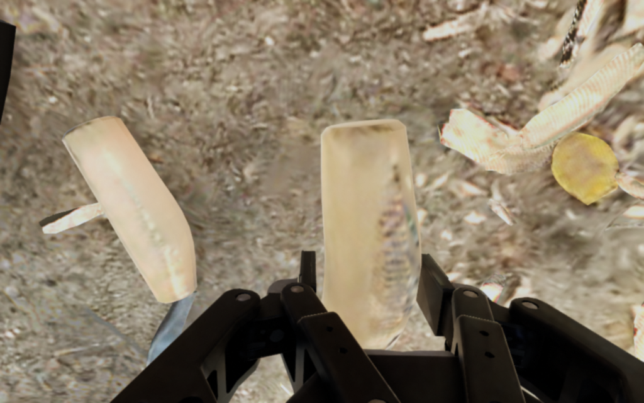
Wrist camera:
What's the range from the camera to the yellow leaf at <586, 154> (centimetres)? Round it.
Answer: 21 cm.
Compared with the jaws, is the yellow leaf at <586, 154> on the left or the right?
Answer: Right.
